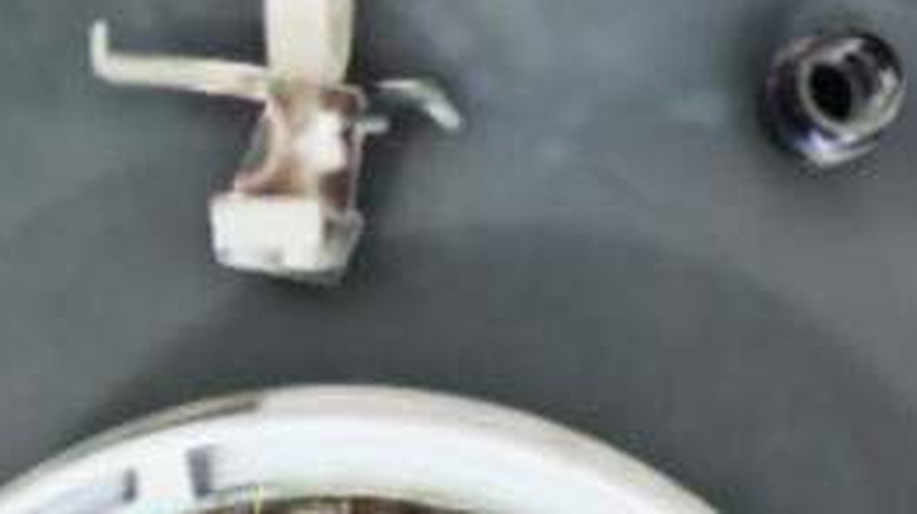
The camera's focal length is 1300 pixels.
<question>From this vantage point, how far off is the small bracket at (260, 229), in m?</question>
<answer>0.226</answer>
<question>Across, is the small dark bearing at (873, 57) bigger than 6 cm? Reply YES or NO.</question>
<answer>NO</answer>
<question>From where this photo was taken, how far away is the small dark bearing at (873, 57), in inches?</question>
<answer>9.1</answer>
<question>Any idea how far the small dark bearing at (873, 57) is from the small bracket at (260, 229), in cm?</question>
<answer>11.3</answer>
